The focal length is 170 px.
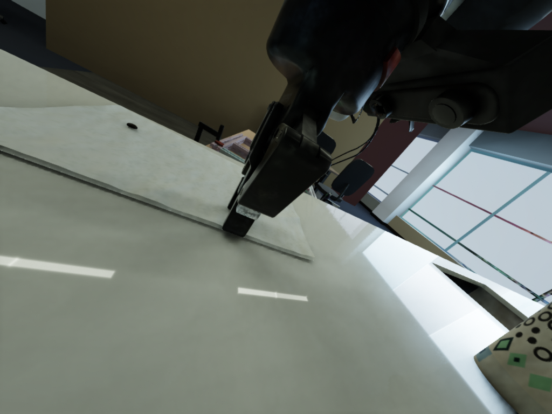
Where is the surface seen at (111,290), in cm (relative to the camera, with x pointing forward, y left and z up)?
(8.3, 7.8, -4.0)

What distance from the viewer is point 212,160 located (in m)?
0.27

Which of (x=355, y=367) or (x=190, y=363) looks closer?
(x=190, y=363)

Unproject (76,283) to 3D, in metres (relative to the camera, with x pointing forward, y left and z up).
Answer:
(0.079, 0.090, -0.034)

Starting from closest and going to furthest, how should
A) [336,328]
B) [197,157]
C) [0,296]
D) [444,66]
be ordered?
[0,296] < [444,66] < [336,328] < [197,157]

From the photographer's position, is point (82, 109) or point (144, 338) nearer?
point (144, 338)

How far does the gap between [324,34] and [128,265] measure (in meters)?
0.15

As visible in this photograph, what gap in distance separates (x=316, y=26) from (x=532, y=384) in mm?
346

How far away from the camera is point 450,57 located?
0.304 feet

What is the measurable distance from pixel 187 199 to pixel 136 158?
6.9 cm

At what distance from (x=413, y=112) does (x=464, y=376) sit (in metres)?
0.26

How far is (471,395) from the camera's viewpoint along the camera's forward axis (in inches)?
6.13

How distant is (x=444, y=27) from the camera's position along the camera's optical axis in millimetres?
91

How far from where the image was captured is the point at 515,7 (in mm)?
126

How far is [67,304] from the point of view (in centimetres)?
7.2

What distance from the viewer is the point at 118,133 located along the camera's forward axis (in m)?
0.19

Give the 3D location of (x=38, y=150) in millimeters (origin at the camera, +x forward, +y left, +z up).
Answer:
(118, 161, 39)

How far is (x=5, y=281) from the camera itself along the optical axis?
0.07 m

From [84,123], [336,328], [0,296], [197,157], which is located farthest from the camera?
[197,157]

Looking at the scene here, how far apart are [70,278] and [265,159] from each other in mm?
104

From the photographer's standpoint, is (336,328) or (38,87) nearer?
(336,328)

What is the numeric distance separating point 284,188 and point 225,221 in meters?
0.07

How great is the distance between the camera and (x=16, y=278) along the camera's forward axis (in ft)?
0.23
